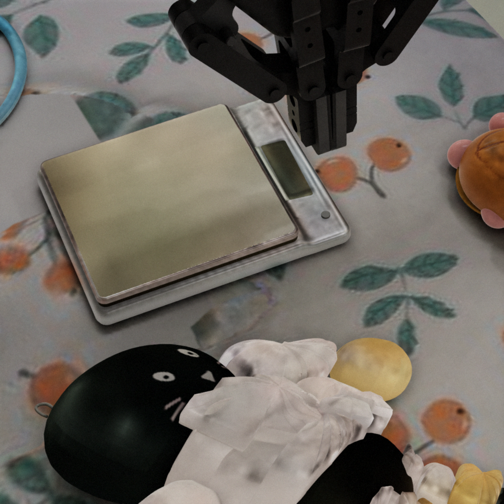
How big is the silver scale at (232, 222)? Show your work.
Physical size ≈ 12.9 cm
Opposite edges: (65, 246), (309, 161)
Size in the image = sqrt((309 - 65)^2 + (246 - 161)^2) = 258 px
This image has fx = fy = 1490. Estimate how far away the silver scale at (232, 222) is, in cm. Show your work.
Depth = focal length * physical size / size in the image = 1490 * 12.9 / 258 = 74.5 cm
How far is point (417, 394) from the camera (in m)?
0.650
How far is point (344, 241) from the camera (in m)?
0.707
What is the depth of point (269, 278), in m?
0.700
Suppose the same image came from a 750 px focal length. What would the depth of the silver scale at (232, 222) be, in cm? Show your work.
Depth = focal length * physical size / size in the image = 750 * 12.9 / 258 = 37.5 cm
